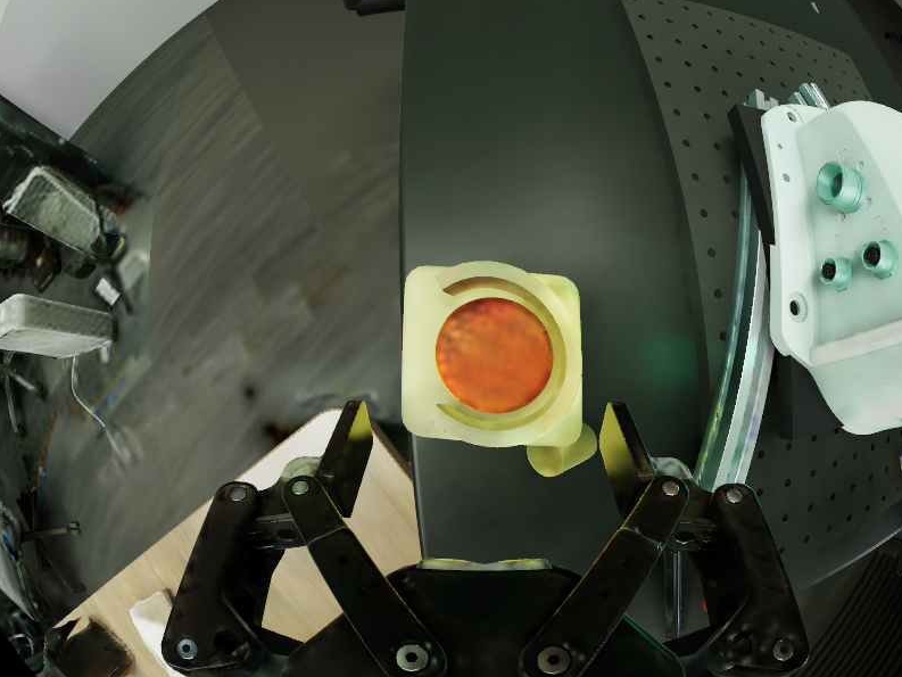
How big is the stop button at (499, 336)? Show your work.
Real span ~ 6.7 cm
Endpoints: (499, 263), (499, 447)
Span in the image = 447 - 263 = 184 px
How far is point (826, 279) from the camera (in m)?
0.153
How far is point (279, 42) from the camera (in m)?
1.366
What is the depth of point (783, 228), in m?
0.178
